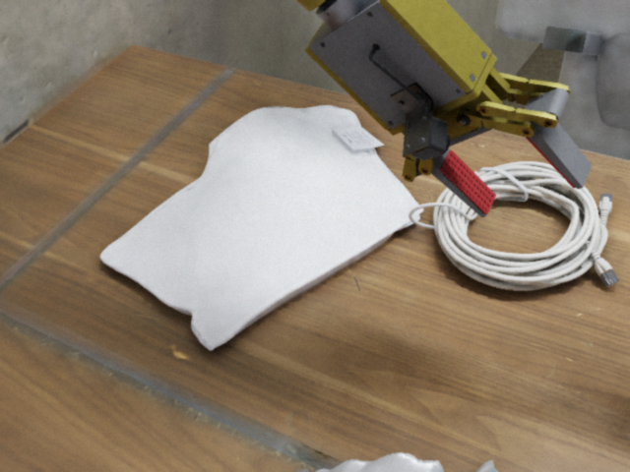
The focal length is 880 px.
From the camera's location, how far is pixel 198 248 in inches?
36.60

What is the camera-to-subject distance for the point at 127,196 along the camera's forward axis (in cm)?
107.8

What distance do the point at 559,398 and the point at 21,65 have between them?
2.759 ft

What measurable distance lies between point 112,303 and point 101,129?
0.34m

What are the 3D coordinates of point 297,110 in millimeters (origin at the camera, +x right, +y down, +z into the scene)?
(-21, -152, 1064)

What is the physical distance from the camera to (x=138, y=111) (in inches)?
47.61

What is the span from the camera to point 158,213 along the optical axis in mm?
997

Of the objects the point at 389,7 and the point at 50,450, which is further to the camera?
the point at 50,450

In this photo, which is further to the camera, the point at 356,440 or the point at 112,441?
the point at 112,441

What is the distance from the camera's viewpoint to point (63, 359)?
2.964ft

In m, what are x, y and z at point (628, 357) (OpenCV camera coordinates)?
(0.277, 0.107, 0.774)

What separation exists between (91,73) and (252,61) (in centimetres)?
37.0

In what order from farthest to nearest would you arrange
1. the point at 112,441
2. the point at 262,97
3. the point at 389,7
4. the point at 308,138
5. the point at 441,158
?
the point at 262,97 > the point at 308,138 > the point at 112,441 > the point at 441,158 > the point at 389,7

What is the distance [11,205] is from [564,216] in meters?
0.68

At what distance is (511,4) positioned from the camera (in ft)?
4.12

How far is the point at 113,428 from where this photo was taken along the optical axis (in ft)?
2.71

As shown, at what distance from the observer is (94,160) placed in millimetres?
1145
